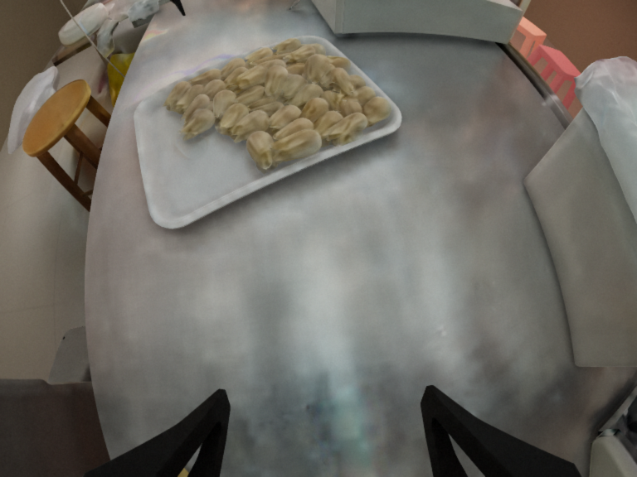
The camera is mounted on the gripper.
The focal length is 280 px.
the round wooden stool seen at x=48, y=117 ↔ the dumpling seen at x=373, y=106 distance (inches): 36.0
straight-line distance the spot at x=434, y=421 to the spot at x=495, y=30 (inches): 26.9
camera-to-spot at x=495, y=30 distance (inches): 15.5
